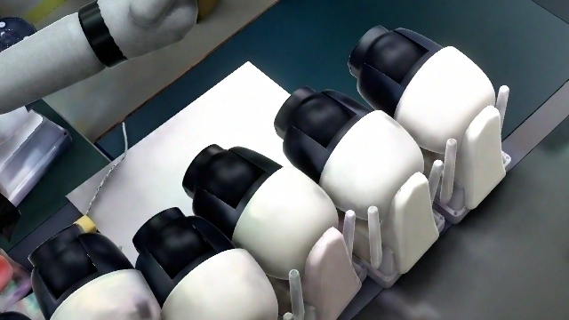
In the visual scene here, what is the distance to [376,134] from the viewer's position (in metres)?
1.036

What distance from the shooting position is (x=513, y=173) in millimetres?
1214

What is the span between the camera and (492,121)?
1081mm

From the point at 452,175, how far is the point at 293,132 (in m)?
0.192

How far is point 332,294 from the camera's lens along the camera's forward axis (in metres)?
1.076

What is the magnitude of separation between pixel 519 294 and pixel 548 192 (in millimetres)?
141

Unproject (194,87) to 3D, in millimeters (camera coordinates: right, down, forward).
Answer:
(-119, -96, 1312)

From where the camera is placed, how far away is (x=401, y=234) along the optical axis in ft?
3.538

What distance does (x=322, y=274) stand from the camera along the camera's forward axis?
1028 millimetres

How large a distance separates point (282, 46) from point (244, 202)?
0.380 metres

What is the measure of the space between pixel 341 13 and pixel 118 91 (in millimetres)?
950

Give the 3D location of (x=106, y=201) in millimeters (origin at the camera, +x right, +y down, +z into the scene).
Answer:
(-221, 51, 1227)

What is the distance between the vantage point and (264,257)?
3.311 feet

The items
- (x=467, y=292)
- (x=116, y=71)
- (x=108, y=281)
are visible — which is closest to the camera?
(x=108, y=281)

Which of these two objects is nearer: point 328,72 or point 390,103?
point 390,103

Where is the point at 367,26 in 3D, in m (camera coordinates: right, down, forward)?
(0.113, -0.182, 1.346)

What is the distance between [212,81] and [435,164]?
15.12 inches

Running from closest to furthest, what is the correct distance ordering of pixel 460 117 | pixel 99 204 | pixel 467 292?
pixel 460 117, pixel 467 292, pixel 99 204

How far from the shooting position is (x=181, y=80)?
1319mm

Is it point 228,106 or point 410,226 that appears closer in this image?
point 410,226

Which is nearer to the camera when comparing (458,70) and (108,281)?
(108,281)

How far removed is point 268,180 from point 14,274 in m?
0.353

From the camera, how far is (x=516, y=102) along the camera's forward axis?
1.266m
